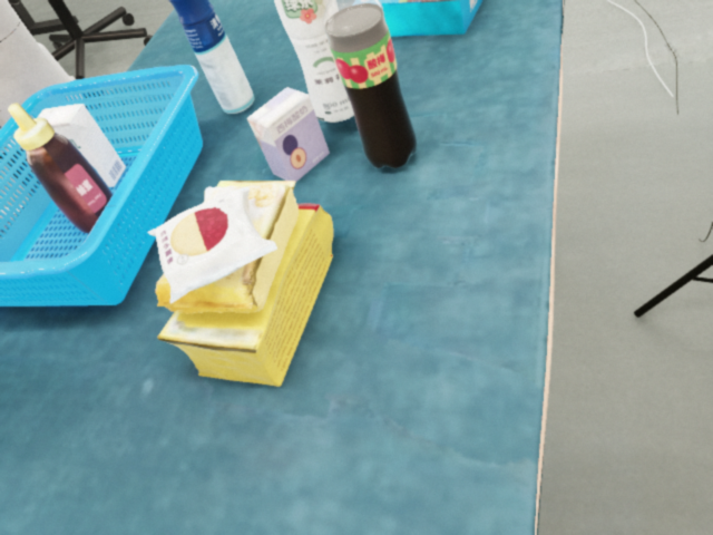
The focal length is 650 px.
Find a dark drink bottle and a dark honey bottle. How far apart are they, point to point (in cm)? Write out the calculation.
Dark drink bottle: pixel (378, 84), depth ≈ 65.8 cm
Dark honey bottle: pixel (84, 198), depth ≈ 77.1 cm
Offset across the image ≈ 36.1 cm
Depth offset = 77.1 − 65.8 = 11.3 cm
Total distance = √(offset across the image² + depth offset²) = √(36.1² + 11.3²) = 37.8 cm
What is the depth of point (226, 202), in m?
0.546
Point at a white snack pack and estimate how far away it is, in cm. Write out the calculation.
Pixel: (235, 240)
Edge pixels: (161, 265), (251, 220)
Span in the image = √((251 − 161)² + (265 − 220)²) = 101 px
Real span ≈ 8.0 cm
Distance = focal length × real span / span in the image = 650 × 8.0 / 101 = 51.5 cm
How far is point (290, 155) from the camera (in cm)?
75.4
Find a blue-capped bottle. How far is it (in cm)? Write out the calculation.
Pixel: (240, 98)
Edge pixels: (200, 23), (242, 111)
Span in the image = √((242 − 200)² + (111 − 23)²) = 98 px
Real span ≈ 13.2 cm
Distance = focal length × real span / span in the image = 650 × 13.2 / 98 = 87.6 cm
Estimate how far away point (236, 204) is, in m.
0.543
